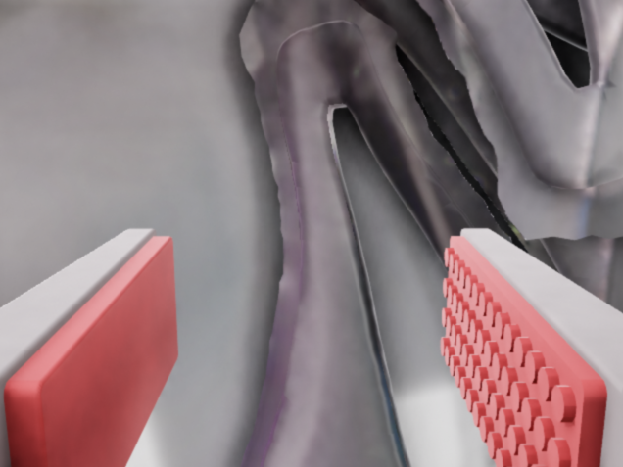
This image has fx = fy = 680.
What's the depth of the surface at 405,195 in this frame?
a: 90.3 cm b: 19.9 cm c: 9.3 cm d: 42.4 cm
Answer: b
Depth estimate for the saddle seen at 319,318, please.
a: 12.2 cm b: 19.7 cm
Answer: b
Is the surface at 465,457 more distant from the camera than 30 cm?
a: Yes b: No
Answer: b
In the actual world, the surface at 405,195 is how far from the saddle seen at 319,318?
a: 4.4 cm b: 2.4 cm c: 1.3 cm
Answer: a
